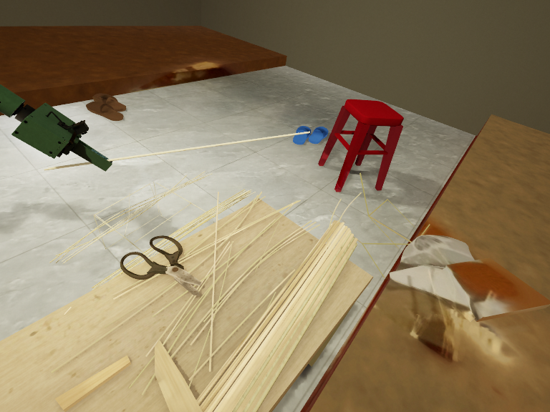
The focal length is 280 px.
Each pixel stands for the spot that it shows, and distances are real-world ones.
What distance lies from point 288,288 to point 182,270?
208mm

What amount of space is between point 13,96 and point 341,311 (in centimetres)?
73.9

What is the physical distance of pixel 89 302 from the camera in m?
0.476

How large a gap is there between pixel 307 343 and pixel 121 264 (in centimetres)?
37.6

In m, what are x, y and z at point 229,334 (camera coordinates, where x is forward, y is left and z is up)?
(0.469, 0.077, -0.218)

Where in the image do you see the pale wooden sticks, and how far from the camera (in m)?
(240, 392), 0.385 m

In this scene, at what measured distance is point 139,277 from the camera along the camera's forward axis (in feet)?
1.674

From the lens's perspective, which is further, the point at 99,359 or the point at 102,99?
the point at 102,99

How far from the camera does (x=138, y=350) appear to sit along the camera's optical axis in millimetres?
429

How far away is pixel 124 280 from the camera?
0.516 metres

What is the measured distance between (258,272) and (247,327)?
0.393 ft

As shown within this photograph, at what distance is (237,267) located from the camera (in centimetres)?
57.6

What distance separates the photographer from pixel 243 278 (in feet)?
1.797

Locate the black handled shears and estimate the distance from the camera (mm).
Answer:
[179,273], 521 mm

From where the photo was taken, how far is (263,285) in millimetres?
551

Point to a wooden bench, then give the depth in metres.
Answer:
(75, 329), 0.439 metres

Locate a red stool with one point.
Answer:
(379, 112)

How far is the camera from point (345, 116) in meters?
1.551

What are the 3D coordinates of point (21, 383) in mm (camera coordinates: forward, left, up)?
(378, 345, -243)

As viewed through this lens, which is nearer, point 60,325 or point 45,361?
point 45,361

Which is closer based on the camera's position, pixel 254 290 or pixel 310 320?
pixel 310 320

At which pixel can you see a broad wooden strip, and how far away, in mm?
[179, 391], 378 mm
